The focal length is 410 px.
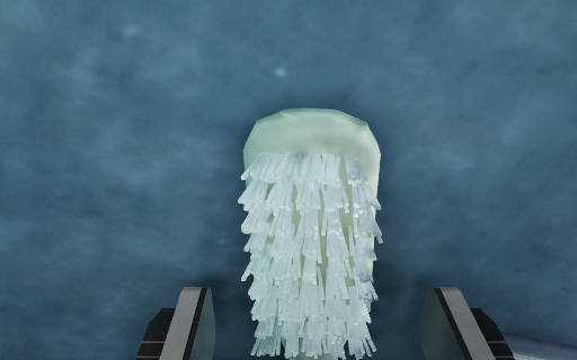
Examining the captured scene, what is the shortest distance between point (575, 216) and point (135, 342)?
14.4cm

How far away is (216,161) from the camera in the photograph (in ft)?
0.350

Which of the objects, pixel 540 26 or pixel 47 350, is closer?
pixel 540 26

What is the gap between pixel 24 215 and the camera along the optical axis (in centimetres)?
11.5

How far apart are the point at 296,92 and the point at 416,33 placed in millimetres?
30

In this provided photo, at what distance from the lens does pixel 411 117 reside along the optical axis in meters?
0.101

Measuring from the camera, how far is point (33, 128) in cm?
10.2

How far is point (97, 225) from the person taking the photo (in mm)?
117

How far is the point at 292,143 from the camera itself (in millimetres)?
97

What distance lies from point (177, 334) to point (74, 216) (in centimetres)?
4.7

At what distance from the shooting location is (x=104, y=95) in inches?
3.85

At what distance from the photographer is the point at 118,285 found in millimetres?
128

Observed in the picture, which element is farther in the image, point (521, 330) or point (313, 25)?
point (521, 330)

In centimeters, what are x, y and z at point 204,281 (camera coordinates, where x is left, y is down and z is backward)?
(2.6, 3.2, -12.7)

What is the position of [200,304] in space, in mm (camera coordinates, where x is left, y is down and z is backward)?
(22, 31, -103)

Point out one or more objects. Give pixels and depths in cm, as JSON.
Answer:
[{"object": "green long handled brush", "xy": [308, 223], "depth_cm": 9.7}]

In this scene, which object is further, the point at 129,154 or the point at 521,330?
the point at 521,330

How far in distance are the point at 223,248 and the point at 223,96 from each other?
0.046 metres
